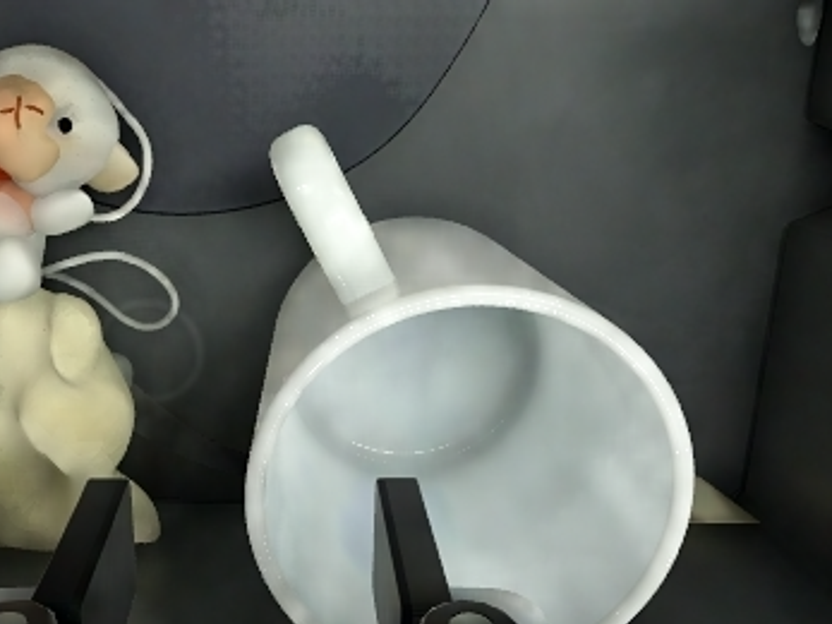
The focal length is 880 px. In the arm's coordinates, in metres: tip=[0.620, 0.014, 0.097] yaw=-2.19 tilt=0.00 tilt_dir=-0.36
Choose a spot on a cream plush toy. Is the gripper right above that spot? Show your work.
Cream plush toy: at (17, 430)
Spot straight below the gripper: (256, 514)
Gap right in the picture ~ -0.060 m
Gap up in the picture ~ -0.010 m, after correcting for the viewing angle (in raw pixels, the point is above the landing spot)
Picture right, in the arm's axes = (cos(yaw), sin(yaw)) = (cos(-2.19), sin(-2.19)) = (-0.580, -0.814)
Picture up, in the arm's axes = (-sin(yaw), cos(yaw)) = (0.814, -0.580)
Move = gap right * picture right + gap up * picture up = -0.060 * (-0.580, -0.814) + (-0.010) * (0.814, -0.580) = (0.027, 0.055) m
Goal = tip + move = (0.620, 0.014) + (0.027, 0.055) = (0.647, 0.069) m
Distance to move = sqrt(0.027**2 + 0.055**2) = 0.061 m
Lined up (within 0.02 m)? 0.061 >= 0.02, so no
